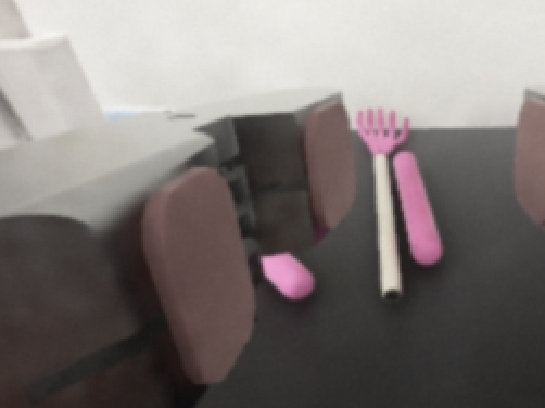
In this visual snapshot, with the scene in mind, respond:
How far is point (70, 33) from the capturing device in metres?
0.461

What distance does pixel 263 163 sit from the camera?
4.45 inches

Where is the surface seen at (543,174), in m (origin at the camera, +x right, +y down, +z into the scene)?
(0.066, -0.008, 0.102)

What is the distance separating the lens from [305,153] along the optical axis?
0.377ft

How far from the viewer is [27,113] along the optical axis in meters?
0.314

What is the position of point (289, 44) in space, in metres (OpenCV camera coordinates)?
(0.023, -0.119, 0.396)

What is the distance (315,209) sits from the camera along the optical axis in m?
0.119

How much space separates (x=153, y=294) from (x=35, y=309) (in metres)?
0.013

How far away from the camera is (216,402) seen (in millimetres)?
162

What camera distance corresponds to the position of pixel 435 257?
7.59 inches

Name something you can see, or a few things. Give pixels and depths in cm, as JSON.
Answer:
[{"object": "white charger plugs", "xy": [59, 90], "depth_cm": 29.7}, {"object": "pink handle grip", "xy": [407, 176], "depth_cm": 25.1}]

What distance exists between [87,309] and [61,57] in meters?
0.262

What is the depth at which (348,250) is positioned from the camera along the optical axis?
0.225 metres
